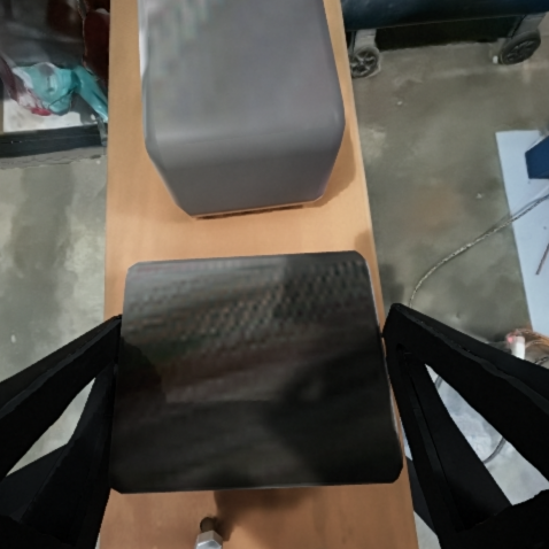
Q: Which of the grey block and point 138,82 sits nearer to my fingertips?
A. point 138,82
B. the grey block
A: B
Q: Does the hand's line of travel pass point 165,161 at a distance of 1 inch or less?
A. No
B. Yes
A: A
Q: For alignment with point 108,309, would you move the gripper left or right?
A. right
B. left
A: B
